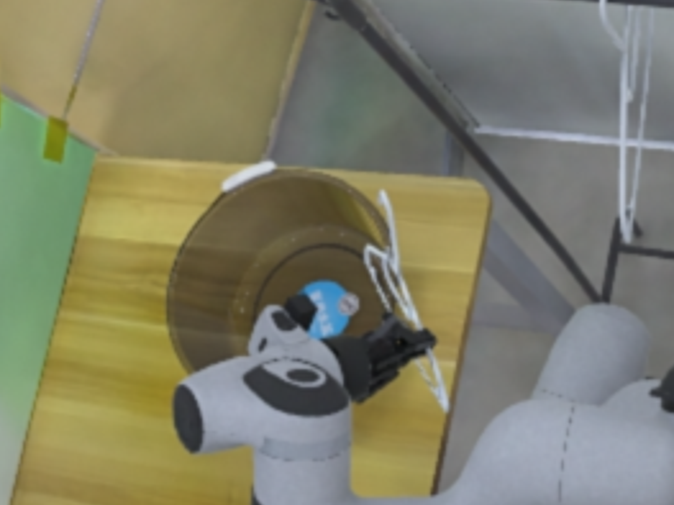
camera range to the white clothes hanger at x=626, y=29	1.51 m
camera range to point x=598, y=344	1.66 m
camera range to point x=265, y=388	1.38 m
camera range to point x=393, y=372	1.60 m
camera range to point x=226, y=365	1.44 m
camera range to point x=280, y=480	1.37 m
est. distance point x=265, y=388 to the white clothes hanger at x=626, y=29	0.52 m
